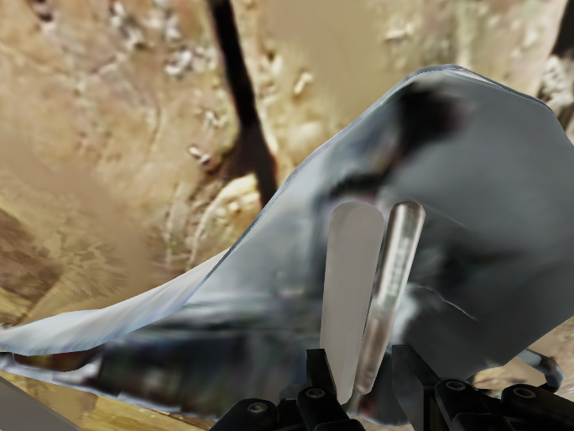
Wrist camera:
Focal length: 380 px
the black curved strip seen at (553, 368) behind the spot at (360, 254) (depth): 0.101 metres
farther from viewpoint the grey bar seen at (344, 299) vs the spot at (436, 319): The spot at (436, 319)
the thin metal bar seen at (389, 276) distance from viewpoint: 0.146 metres
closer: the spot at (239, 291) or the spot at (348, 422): The spot at (348, 422)
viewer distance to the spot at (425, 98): 0.108 metres
